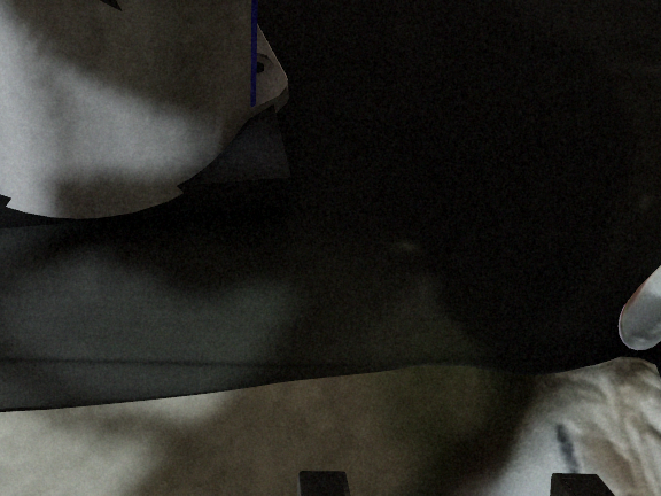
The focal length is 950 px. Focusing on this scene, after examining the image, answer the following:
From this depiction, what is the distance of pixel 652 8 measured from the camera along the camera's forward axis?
1.862ft

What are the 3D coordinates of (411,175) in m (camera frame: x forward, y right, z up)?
(0.458, 0.039, 0.035)

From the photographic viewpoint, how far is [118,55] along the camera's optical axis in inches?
13.87

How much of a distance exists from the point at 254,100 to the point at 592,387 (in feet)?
0.636

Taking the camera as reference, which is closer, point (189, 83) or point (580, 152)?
point (189, 83)

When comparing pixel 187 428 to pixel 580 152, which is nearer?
pixel 187 428

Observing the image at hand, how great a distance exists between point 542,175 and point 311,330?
5.92 inches

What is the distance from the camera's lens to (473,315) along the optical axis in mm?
407

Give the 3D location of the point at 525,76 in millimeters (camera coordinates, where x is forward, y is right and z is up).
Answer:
(514, 105, 92)

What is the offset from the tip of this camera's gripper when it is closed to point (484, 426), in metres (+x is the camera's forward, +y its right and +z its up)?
(0.200, 0.040, -0.021)

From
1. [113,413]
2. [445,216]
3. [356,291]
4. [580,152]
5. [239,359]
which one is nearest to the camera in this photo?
[113,413]

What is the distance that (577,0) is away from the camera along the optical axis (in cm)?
56.5

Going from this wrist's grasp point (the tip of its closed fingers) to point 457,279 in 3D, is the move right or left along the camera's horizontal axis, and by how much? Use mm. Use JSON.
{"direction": "right", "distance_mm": 36}

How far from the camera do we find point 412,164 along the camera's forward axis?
0.463m

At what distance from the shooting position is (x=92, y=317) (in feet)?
1.265

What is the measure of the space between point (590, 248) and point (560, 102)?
0.326ft

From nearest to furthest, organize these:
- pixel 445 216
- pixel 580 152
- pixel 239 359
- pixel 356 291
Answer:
pixel 239 359 → pixel 356 291 → pixel 445 216 → pixel 580 152

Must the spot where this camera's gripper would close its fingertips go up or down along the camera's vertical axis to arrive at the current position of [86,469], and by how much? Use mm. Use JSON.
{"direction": "down", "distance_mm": 31}

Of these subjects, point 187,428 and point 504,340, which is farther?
point 504,340

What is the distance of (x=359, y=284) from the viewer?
1.353 ft

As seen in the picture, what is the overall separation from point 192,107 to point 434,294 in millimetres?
131

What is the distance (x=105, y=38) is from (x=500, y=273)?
0.647 ft

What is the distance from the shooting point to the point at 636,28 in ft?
1.813

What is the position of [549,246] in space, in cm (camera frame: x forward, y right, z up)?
(43.7, 10.0, 0.1)

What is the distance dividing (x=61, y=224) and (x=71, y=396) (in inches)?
3.43

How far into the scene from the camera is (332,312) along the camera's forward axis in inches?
15.79

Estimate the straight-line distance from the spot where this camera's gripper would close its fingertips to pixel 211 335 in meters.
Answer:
0.230
